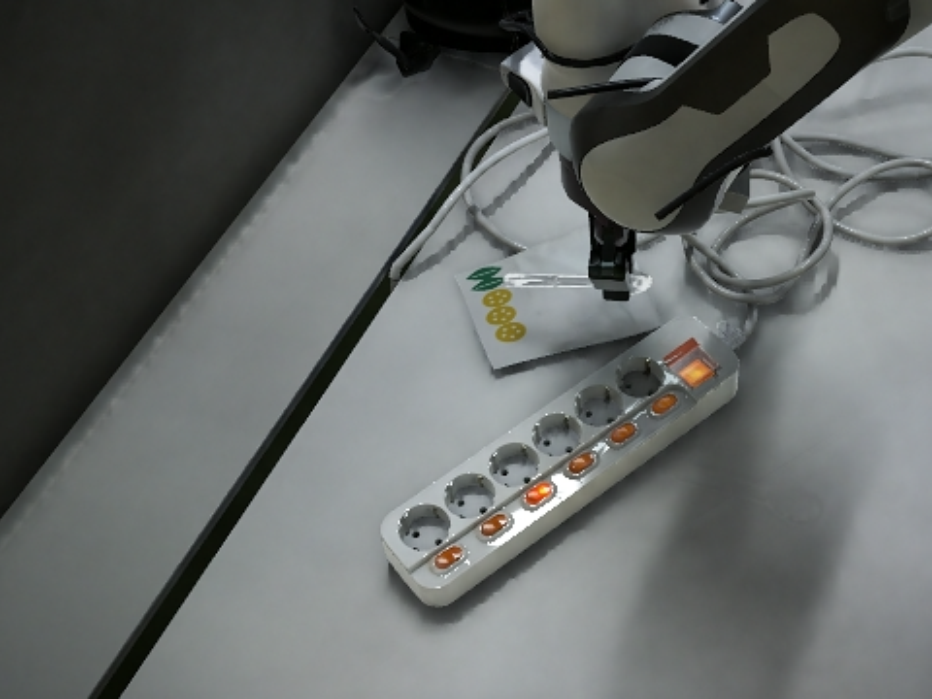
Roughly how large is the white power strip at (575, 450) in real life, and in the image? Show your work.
True span ≈ 34.2 cm
Endpoints: (398, 573), (743, 334)
Apparent span = √((743 − 398)² + (573 − 334)²) = 420 px
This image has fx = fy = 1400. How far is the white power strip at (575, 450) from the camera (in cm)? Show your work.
Distance = focal length × true span ÷ apparent span = 1400 × 34.2 ÷ 420 = 114.0 cm
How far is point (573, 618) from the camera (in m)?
1.033
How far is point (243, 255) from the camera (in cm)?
124.4
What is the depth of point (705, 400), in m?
1.106
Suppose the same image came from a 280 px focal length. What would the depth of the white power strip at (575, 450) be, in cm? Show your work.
Distance = focal length × true span ÷ apparent span = 280 × 34.2 ÷ 420 = 22.8 cm
